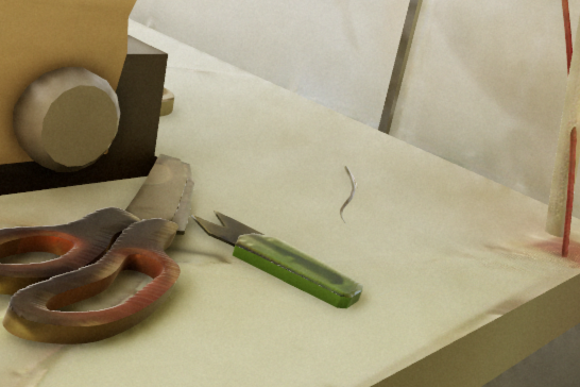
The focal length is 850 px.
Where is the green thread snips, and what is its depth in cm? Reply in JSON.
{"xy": [283, 254], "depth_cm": 42.9}
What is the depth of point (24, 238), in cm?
37.9
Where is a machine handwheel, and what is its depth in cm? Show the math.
Position in the image: (68, 103)
Opposite edges: (29, 156), (106, 79)
Size in pixels = √((106 − 29)² + (156 − 79)²) = 109 px
True size ≈ 5.8 cm
Depth = focal length × true size / size in pixels = 850 × 5.8 / 109 = 45.2 cm
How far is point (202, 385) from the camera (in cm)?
32.5
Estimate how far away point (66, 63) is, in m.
0.45
